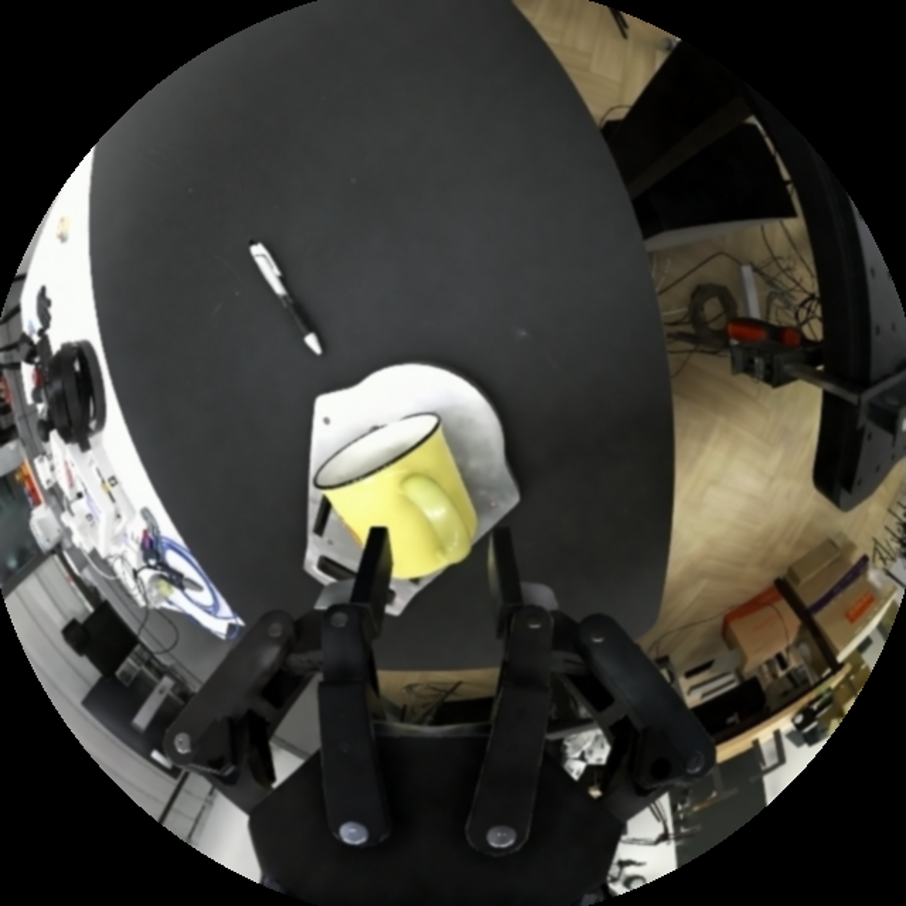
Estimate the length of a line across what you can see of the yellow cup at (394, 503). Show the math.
Actual size ≈ 8.1 cm
Edge pixels: (345, 523), (461, 478)
Size in the image = √((461 − 345)² + (523 − 478)²) = 124 px
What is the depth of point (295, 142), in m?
0.176
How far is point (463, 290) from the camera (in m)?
0.226
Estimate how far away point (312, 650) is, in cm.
7.4
